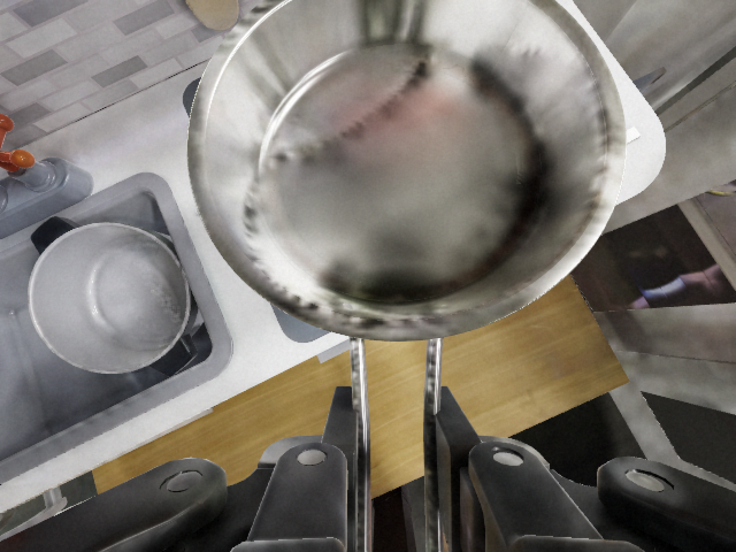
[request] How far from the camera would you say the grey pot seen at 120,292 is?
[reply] 318 mm
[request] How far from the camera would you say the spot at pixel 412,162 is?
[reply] 116 mm
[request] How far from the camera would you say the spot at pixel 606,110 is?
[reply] 89 mm
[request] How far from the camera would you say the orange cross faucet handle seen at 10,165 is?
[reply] 233 mm
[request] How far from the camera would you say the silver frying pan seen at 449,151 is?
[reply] 115 mm
